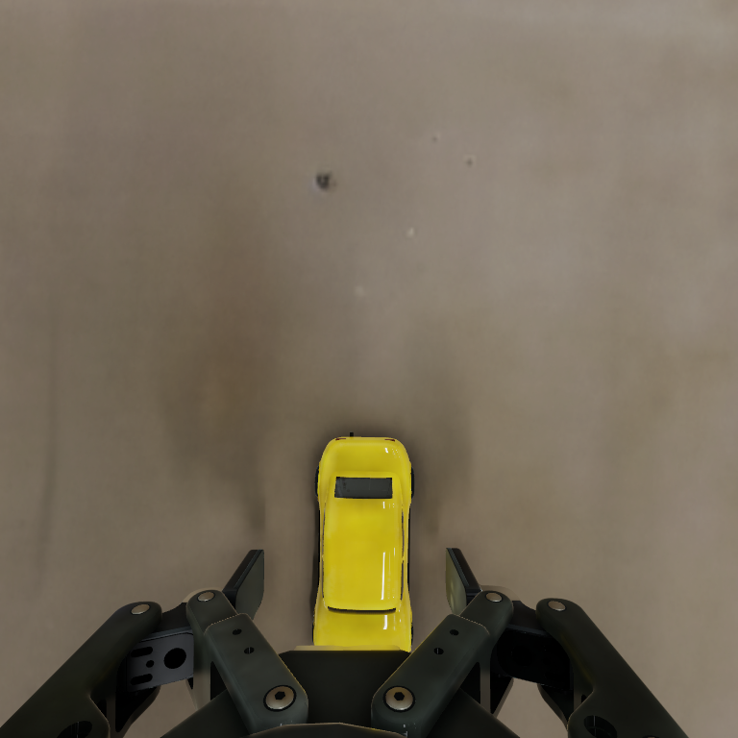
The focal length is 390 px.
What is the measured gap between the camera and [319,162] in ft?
0.665

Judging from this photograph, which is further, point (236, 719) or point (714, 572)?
point (714, 572)

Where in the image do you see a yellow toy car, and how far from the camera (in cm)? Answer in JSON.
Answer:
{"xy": [367, 576], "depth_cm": 16.0}

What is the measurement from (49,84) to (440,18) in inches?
8.22

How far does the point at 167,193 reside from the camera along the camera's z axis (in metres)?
0.203

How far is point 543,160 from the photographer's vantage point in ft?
0.658

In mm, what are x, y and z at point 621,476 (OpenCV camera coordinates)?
(126, 53, 195)

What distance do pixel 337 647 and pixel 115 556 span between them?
0.150m

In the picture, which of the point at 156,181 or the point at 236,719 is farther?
the point at 156,181

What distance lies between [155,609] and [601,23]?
0.326 metres

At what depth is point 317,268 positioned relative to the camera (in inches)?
7.91

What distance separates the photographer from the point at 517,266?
0.199 metres

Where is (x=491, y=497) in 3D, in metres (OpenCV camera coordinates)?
(0.061, 0.064, 0.196)

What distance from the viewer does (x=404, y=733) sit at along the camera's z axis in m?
0.077

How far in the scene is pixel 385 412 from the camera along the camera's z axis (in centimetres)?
19.8

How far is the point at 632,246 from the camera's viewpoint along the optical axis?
19.8cm

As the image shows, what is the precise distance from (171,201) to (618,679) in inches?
9.98
